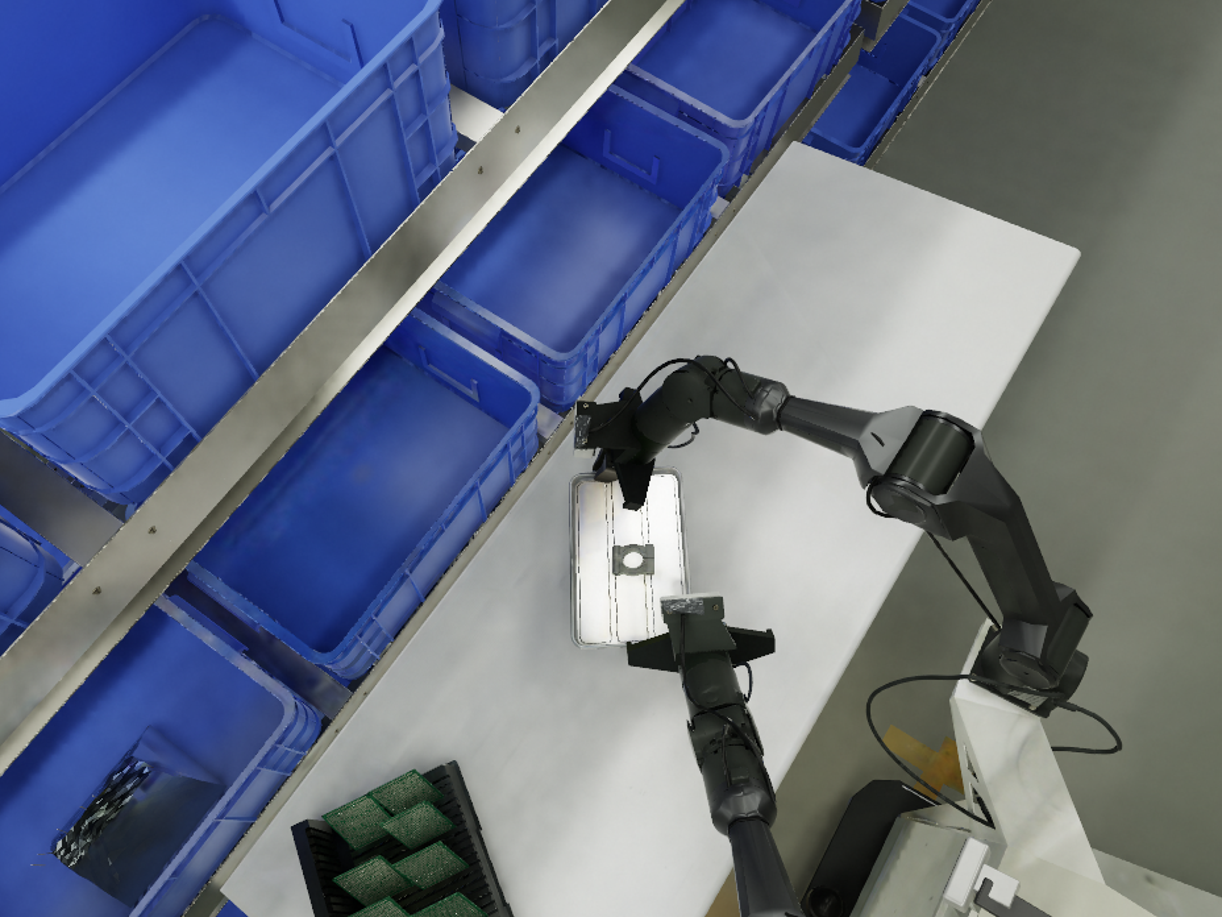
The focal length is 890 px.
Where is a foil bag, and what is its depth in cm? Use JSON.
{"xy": [156, 774], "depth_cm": 101.6}
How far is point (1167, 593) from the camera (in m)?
1.826
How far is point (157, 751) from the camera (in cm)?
106.6
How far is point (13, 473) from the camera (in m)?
0.661
